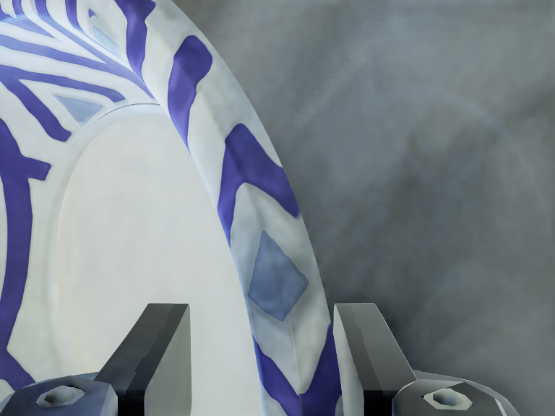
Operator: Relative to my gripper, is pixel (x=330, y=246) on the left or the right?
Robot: right
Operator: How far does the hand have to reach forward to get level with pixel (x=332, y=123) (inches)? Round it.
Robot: 1 in
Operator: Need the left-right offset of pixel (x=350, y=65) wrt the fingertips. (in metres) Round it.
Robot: 0.02 m to the right
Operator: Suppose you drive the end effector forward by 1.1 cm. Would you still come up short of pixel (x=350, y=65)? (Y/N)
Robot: Y
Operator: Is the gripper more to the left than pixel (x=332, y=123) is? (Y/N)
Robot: Y
